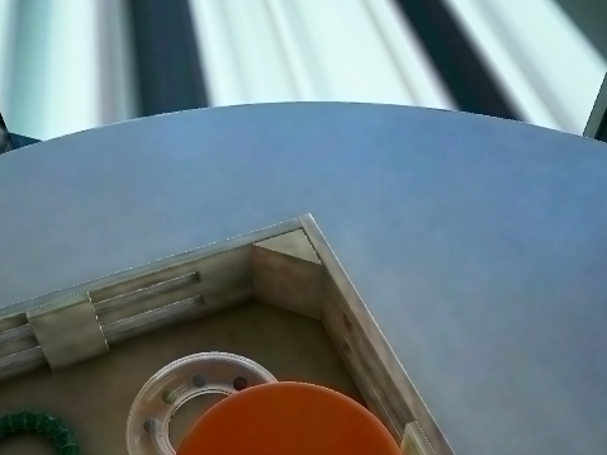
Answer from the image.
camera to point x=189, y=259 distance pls About 37.4 cm.
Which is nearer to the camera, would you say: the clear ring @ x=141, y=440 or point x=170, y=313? The clear ring @ x=141, y=440.
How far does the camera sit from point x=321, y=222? About 46.9 cm.
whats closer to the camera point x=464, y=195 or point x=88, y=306 Point x=88, y=306.
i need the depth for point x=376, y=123 About 53.9 cm.
